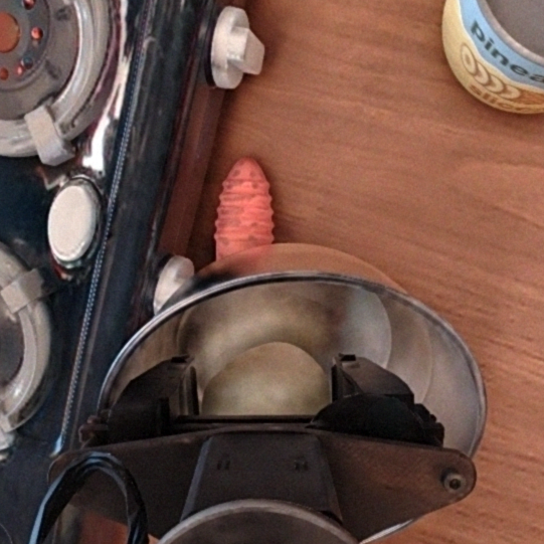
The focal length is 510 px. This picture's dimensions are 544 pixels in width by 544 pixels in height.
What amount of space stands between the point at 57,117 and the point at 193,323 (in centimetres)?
8.5

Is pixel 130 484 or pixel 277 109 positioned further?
pixel 277 109

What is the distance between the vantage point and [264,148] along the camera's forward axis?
20.7 cm

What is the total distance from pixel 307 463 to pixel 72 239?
11.6 cm

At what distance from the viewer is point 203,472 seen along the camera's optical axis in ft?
0.332

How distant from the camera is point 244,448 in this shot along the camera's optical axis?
0.112 meters

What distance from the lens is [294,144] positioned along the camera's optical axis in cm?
20.5

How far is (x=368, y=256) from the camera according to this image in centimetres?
20.4

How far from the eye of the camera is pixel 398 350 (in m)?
0.195

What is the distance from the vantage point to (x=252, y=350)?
0.581ft

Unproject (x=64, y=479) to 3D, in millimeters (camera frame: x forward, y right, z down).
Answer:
(95, -39, 39)

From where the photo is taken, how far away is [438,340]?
0.532 ft

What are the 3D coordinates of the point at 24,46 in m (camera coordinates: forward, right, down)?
(0.173, -0.083, -0.076)

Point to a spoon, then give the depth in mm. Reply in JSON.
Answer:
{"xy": [241, 215], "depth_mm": 196}

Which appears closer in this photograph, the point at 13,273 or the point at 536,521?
the point at 13,273

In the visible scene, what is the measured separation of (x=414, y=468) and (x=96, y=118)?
149 mm

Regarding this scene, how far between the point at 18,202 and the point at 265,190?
92 millimetres

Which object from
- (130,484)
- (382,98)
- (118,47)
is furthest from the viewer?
(382,98)
